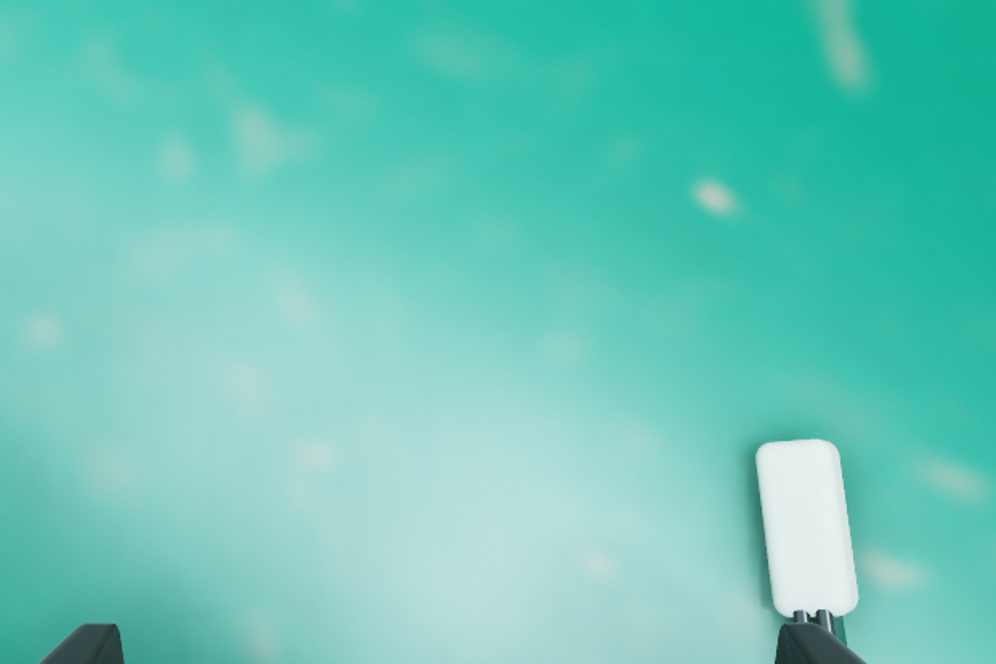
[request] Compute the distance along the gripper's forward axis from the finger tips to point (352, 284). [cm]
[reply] 6.2
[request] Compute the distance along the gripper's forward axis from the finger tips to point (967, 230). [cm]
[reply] 6.6
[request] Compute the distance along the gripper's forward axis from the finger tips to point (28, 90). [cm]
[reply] 7.9
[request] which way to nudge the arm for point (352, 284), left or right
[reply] left
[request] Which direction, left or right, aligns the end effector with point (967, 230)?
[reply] right
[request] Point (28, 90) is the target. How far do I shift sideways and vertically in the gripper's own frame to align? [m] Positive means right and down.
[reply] [-0.052, -0.020]
